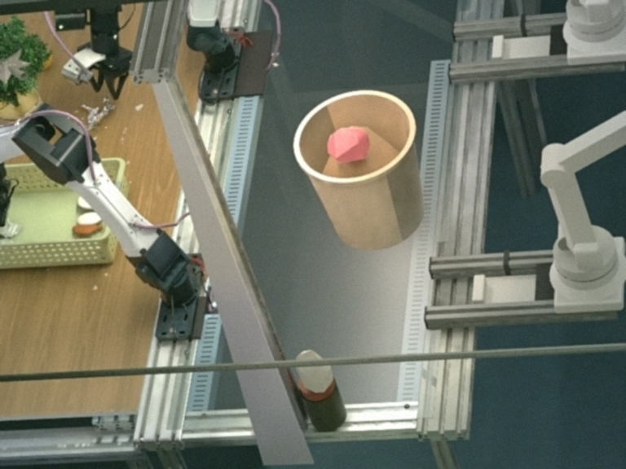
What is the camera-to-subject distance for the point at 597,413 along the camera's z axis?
4957 mm

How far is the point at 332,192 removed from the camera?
4237 mm

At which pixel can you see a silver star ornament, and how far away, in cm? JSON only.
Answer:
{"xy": [10, 67], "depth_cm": 459.8}

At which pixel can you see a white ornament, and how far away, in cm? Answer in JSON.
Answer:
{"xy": [84, 223], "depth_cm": 455.7}

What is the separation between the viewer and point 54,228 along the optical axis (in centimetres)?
459.2

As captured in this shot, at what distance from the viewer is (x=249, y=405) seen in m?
4.062

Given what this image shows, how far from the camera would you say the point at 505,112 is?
5183 mm

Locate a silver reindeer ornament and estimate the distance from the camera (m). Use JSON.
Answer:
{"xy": [94, 116], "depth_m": 4.751}

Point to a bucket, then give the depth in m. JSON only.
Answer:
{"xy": [378, 199], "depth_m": 4.240}

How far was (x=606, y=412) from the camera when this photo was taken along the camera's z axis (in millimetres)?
4953

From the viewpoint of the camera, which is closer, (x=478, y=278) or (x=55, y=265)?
(x=478, y=278)

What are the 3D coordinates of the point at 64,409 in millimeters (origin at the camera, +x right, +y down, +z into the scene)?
(-454, 320, 4290)

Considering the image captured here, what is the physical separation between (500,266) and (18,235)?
98.5 centimetres

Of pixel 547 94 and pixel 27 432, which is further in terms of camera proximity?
pixel 547 94

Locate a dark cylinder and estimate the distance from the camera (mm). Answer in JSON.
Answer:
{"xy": [323, 412], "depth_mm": 4079}

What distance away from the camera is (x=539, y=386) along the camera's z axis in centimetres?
503.7

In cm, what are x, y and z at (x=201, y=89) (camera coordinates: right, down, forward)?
(-22.5, -29.4, 473.7)

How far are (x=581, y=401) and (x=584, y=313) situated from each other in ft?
2.886

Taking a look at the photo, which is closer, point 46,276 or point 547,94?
point 46,276

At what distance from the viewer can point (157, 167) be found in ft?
15.234

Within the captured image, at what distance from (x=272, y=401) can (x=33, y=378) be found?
43.9 cm

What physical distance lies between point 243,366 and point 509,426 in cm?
134.5
